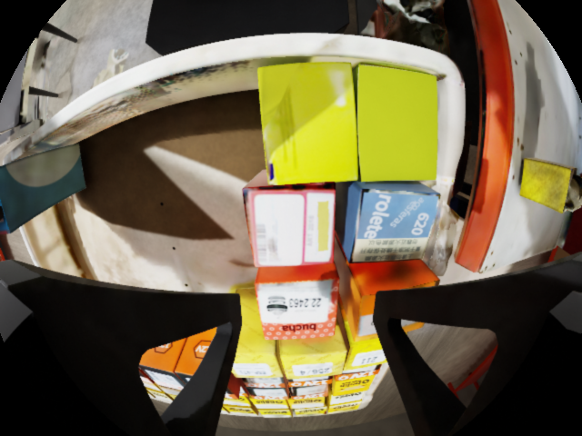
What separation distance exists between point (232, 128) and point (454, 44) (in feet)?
2.669

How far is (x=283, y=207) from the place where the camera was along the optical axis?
0.423 feet

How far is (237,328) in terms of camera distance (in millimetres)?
73

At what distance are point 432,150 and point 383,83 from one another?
0.179 ft

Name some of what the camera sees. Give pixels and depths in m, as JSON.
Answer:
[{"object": "yellow box", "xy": [337, 390], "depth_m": 0.227}, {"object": "lime green box", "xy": [314, 153], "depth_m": 0.119}, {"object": "blue box", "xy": [56, 170], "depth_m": 0.132}]

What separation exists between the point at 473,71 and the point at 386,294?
88.7cm

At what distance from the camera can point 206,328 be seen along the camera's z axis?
0.153ft

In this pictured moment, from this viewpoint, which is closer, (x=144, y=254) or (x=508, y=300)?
(x=508, y=300)

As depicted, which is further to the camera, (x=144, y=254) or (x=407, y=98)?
(x=144, y=254)

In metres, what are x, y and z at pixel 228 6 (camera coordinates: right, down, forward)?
(-0.173, -0.589, 0.375)

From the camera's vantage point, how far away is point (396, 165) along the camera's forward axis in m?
0.120

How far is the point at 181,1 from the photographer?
347 mm

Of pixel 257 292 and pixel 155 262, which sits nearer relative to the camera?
pixel 257 292

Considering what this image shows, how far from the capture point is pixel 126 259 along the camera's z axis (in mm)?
241

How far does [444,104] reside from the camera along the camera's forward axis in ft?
0.355

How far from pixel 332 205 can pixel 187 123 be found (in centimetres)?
16.1

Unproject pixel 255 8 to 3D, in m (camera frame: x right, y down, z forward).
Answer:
(-0.098, -0.572, 0.384)

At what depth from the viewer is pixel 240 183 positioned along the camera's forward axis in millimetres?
206
